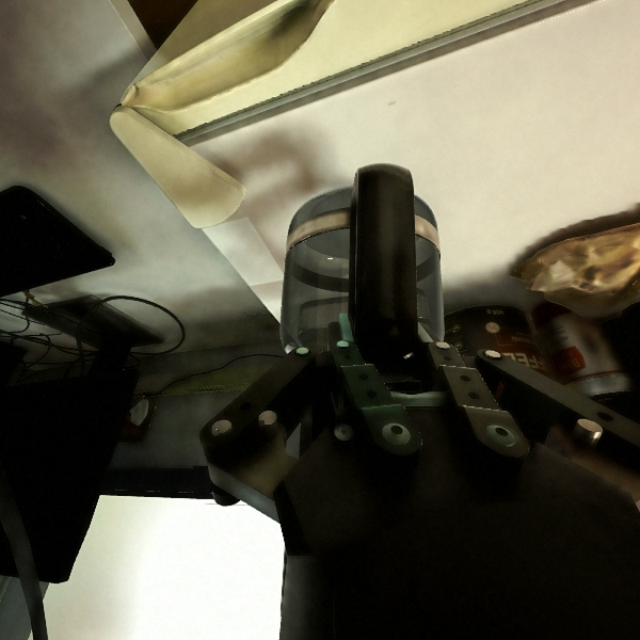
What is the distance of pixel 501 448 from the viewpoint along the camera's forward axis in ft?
0.21

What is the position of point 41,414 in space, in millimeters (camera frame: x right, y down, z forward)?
(-605, 205, 585)

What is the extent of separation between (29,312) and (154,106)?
0.79 meters

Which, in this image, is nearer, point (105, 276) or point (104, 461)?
point (104, 461)

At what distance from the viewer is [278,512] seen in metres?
0.06

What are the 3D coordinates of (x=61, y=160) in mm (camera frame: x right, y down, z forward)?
(-356, -219, 376)

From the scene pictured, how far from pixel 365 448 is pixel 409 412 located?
2.2 cm

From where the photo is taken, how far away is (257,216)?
0.962 ft

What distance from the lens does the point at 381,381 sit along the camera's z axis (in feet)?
0.29

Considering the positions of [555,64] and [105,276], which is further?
[105,276]

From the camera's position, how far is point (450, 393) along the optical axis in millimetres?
87

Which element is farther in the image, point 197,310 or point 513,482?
point 197,310

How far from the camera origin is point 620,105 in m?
0.21

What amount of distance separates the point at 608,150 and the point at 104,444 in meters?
0.78

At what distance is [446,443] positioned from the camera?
7.5 centimetres

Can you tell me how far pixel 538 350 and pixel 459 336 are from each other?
10.8 centimetres

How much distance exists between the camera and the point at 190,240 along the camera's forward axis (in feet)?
1.64
